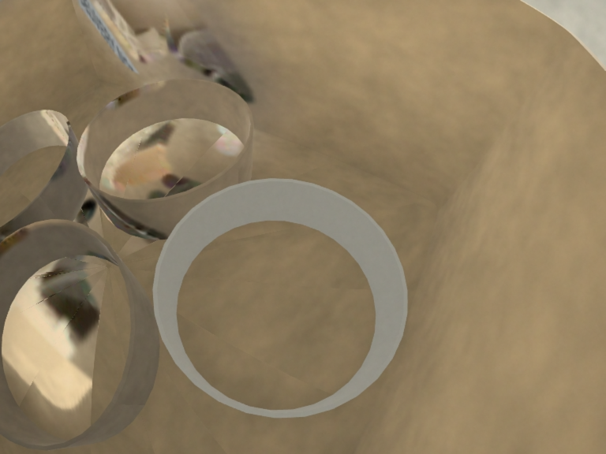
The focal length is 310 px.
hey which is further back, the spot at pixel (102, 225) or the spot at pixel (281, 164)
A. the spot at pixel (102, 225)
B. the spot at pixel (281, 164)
B.
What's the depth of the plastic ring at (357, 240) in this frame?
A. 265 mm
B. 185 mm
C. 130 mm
C.
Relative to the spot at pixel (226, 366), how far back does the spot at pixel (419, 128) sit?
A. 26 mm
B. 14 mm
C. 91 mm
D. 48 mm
A.
